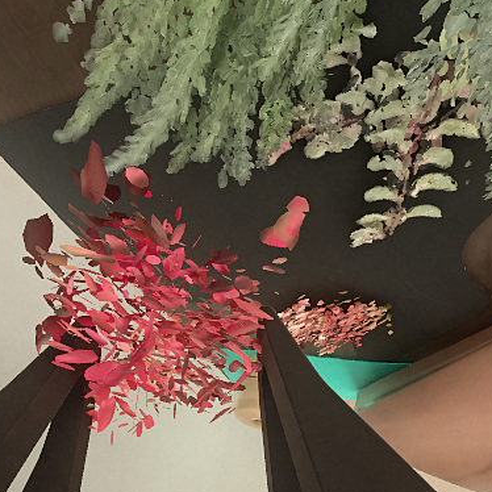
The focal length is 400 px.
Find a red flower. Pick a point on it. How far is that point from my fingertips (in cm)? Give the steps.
Where the fingertips would meet: pixel (176, 326), depth ~ 11.1 cm
Red flower: pixel (241, 328), depth ~ 10.0 cm
Forward = object depth - fingertip depth = 10.0 - 11.1 = -1.1 cm
Right of the fingertips ~ 1.7 cm
Down from the fingertips ~ -0.1 cm
Distance = sqrt(forward**2 + right**2 + down**2) = sqrt((-1.1)**2 + 1.7**2 + (-0.1)**2) = 2.0 cm
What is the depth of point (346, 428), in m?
0.063
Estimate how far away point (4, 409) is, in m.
0.071
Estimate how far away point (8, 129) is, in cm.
31.0
